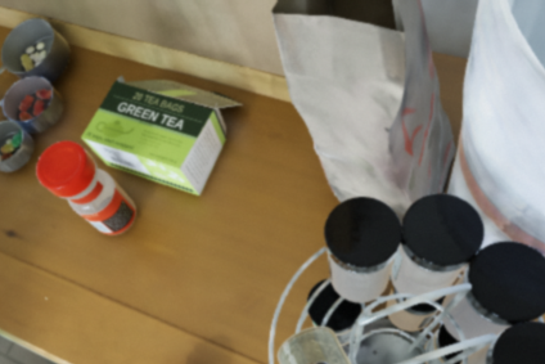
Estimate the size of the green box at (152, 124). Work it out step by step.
Actual span ≈ 15.0 cm
Endpoints: (99, 107), (222, 148)
Span in the image = √((222 − 99)² + (148 − 107)²) = 130 px
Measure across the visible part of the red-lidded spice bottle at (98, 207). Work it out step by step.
Actual span ≈ 5.1 cm
Endpoints: (87, 219), (120, 186)
Span in the image = √((120 − 87)² + (219 − 186)²) = 47 px
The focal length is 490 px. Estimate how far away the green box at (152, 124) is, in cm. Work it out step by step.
Distance = focal length × actual span / span in the image = 490 × 15.0 / 130 = 56.5 cm
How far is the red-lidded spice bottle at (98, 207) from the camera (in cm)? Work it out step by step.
Distance = focal length × actual span / span in the image = 490 × 5.1 / 47 = 53.2 cm
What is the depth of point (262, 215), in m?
0.562
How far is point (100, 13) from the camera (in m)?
0.614
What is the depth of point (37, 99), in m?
0.680
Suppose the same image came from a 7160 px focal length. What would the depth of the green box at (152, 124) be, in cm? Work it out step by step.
Distance = focal length × actual span / span in the image = 7160 × 15.0 / 130 = 826.2 cm
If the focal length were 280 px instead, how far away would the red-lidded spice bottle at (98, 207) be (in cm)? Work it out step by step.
Distance = focal length × actual span / span in the image = 280 × 5.1 / 47 = 30.4 cm
